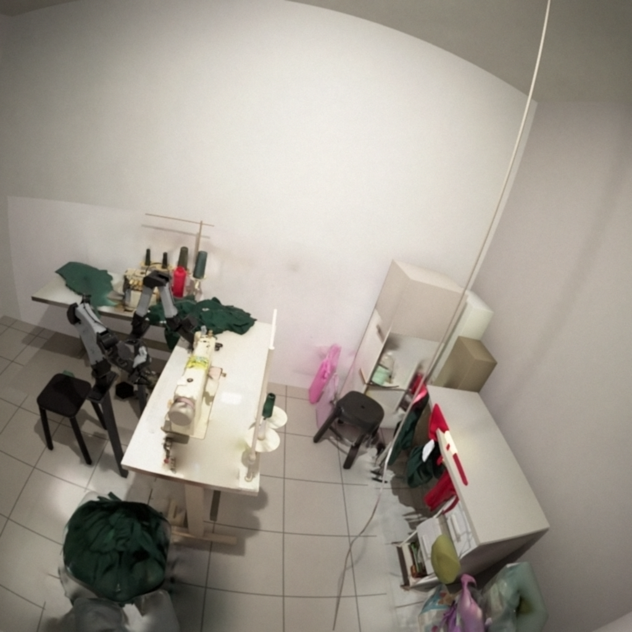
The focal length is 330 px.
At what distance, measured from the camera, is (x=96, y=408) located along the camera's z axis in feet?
5.70

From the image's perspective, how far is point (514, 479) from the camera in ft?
4.68

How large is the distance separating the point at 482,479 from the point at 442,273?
4.994 ft

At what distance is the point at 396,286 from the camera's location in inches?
86.36

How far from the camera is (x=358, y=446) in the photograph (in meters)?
2.16

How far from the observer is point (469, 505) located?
4.093 feet

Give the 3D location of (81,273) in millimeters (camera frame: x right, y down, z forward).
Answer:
(-1737, -318, 1999)

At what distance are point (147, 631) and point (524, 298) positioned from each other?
2774 millimetres

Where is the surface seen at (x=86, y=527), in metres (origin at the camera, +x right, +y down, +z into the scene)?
(-1.144, 1.055, 1.118)

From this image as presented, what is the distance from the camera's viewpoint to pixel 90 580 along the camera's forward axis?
3.081ft

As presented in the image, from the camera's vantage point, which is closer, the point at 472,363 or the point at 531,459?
the point at 531,459

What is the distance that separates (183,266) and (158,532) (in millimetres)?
1685

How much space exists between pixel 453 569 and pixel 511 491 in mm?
704

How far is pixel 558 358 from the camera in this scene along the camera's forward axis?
148.0 cm

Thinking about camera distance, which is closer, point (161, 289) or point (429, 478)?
point (161, 289)

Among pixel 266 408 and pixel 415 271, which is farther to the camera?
pixel 415 271

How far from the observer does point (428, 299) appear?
6.868ft
